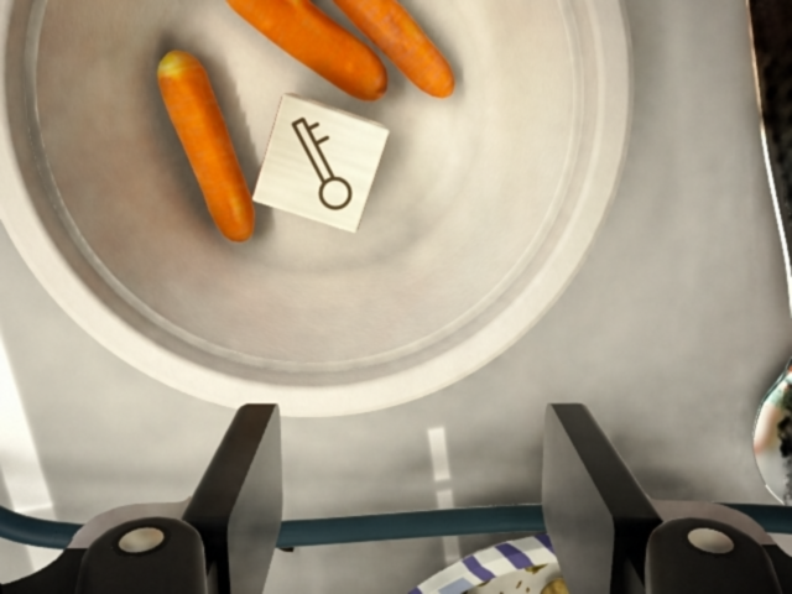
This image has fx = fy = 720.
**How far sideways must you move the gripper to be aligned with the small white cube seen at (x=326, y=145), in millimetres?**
22 millimetres left

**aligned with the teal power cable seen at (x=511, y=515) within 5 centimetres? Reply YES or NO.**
NO

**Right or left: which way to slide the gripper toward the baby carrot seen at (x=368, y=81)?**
left

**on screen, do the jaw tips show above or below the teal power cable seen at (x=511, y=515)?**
above

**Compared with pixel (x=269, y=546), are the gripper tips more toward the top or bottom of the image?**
top

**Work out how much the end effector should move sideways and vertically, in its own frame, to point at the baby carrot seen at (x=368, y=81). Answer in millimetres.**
11 millimetres left and 65 millimetres up

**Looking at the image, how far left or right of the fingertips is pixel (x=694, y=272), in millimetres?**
100 millimetres right

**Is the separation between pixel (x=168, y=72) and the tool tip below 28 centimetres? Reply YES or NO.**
YES

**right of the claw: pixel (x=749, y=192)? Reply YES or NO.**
YES

